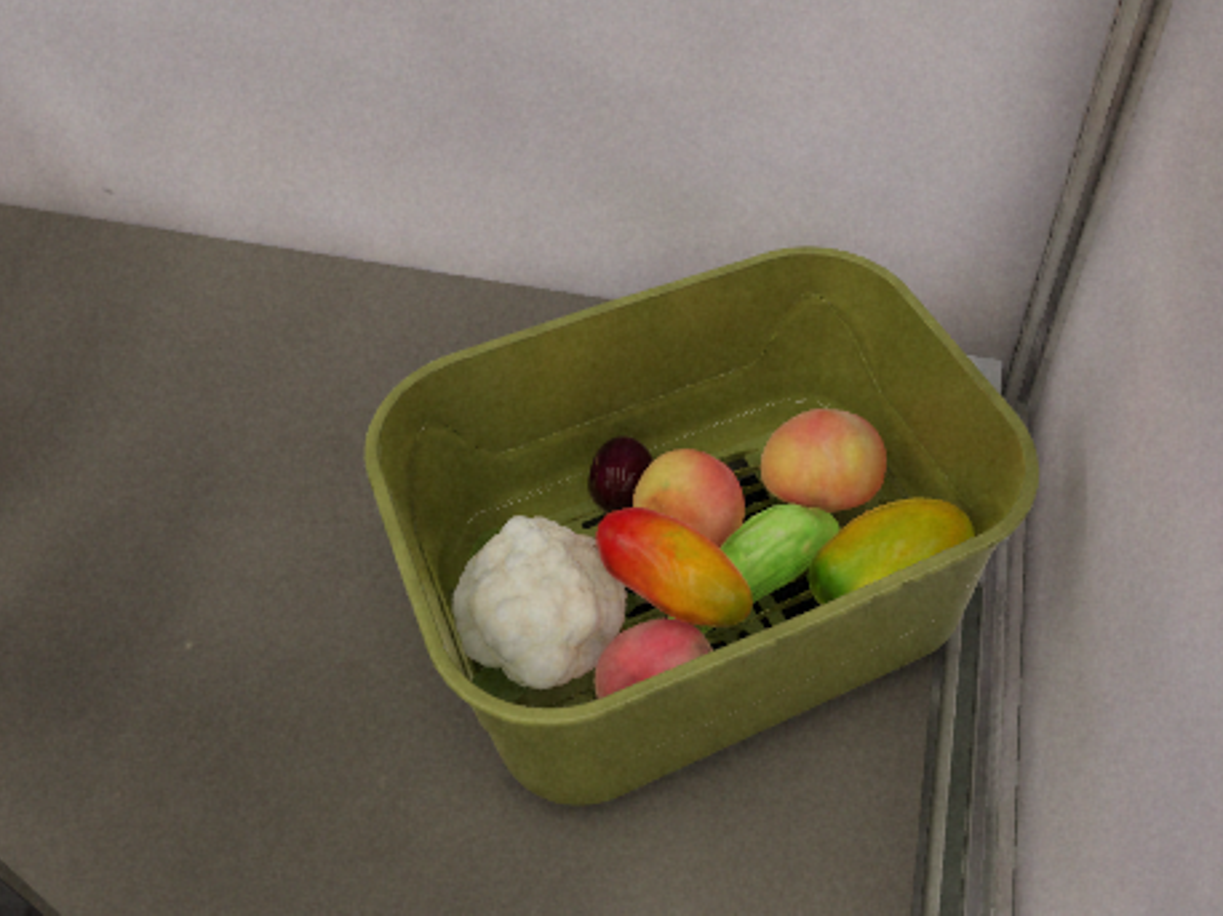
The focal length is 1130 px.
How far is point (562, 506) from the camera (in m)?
0.849
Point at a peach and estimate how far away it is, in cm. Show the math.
Location: (813, 455)
Edge pixels: (761, 460), (885, 460)
Span in the image = 885 - 761 = 124 px
Actual span ≈ 8.9 cm
Depth = focal length * actual span / span in the image = 1130 * 8.9 / 124 = 81.1 cm
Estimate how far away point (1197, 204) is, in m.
0.562
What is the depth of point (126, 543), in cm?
85.3
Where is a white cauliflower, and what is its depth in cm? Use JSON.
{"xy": [540, 607], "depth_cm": 68.8}
